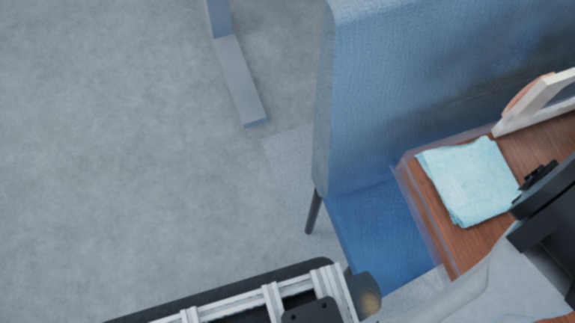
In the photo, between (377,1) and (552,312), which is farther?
(377,1)

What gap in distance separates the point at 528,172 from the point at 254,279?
406 millimetres

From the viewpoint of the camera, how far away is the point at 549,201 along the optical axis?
357 millimetres

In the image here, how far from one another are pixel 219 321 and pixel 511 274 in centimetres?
42.3

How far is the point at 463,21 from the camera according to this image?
64.1 centimetres

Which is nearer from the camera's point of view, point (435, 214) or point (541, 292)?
point (541, 292)

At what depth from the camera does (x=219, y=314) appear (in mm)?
674

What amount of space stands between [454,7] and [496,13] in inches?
2.95

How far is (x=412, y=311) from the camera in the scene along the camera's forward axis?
0.476 m

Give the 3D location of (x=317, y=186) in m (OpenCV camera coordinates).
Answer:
(0.055, 0.047, 0.981)

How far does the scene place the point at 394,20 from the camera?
59.5 centimetres

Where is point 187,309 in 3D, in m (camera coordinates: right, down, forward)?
(-0.125, 0.186, 0.662)

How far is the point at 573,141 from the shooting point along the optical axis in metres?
0.753

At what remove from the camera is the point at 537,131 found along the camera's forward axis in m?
0.757

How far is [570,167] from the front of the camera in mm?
342

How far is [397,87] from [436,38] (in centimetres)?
8.7

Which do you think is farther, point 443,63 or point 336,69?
point 443,63
